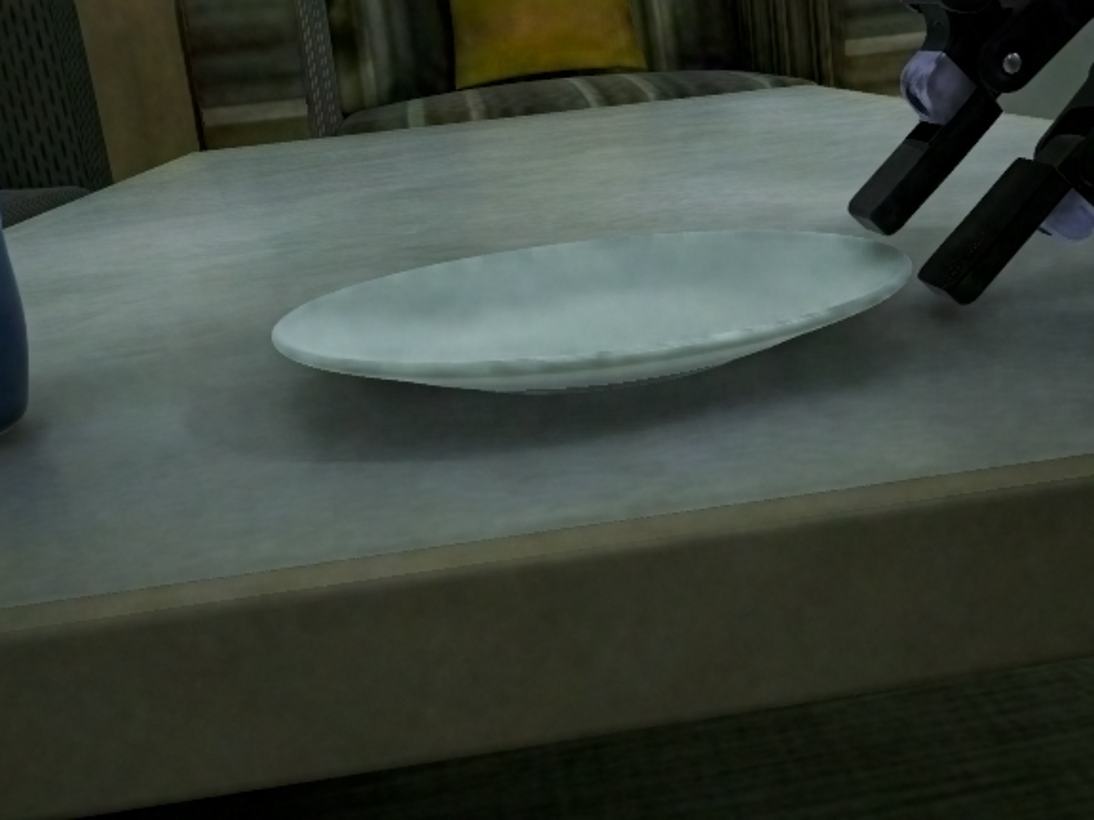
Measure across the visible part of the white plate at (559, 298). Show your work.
Real span ~ 12.7 cm
Edges: (279, 352), (909, 278)
Span in the image = sqrt((909 - 279)**2 + (352 - 278)**2) = 634 px
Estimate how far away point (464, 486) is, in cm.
24.0
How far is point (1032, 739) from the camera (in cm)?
100.7
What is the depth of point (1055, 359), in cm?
28.2
